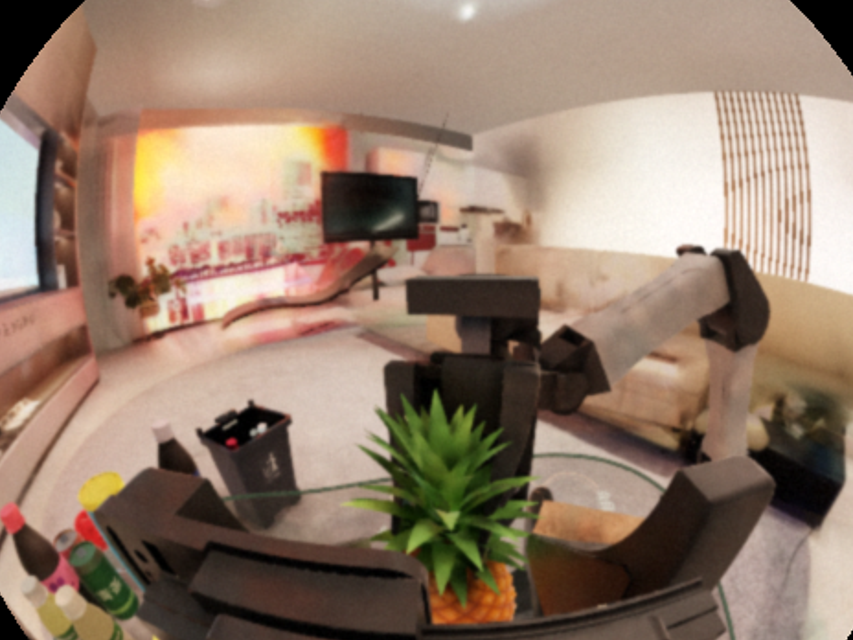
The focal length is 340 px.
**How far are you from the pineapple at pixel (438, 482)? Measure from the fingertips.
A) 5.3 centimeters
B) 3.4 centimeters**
B

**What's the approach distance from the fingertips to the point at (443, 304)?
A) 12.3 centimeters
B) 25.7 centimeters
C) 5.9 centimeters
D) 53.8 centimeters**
A

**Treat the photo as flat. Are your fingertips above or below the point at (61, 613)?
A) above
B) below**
A

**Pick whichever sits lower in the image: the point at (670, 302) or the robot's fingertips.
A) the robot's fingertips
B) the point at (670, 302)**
A

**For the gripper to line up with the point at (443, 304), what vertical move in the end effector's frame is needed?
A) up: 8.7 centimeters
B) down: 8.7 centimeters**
A

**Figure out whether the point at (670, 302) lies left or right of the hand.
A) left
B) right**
B

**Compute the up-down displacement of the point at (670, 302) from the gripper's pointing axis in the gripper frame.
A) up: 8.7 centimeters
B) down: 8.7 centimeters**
A

